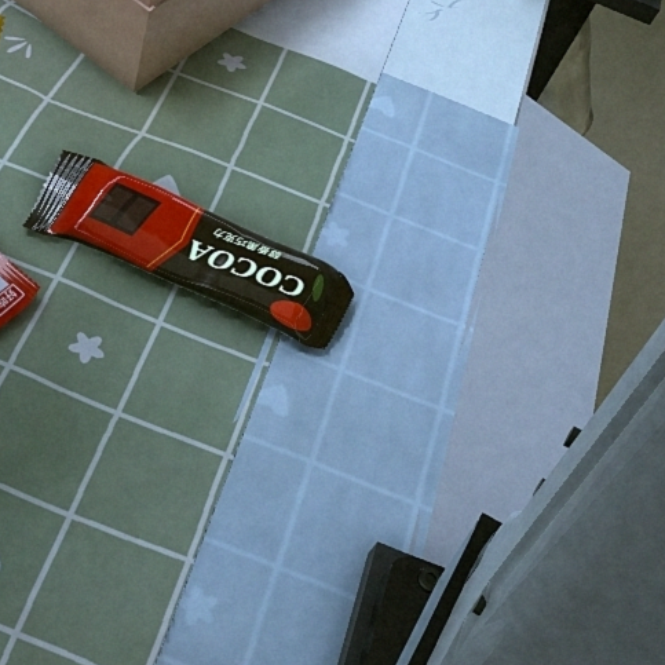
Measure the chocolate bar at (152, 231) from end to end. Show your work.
Physical size ≈ 14.7 cm
Edges: (42, 185), (345, 312)
Size in the image = √((345 − 42)² + (312 − 185)²) = 329 px
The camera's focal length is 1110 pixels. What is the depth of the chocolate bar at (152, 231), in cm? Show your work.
Distance from the camera = focal length × physical size / size in the image = 1110 × 14.7 / 329 = 49.6 cm
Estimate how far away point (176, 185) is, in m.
0.524
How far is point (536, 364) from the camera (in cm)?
51.7
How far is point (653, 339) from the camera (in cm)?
17.3
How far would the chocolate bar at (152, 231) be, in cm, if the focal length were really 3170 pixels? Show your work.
Distance from the camera = focal length × physical size / size in the image = 3170 × 14.7 / 329 = 141.6 cm
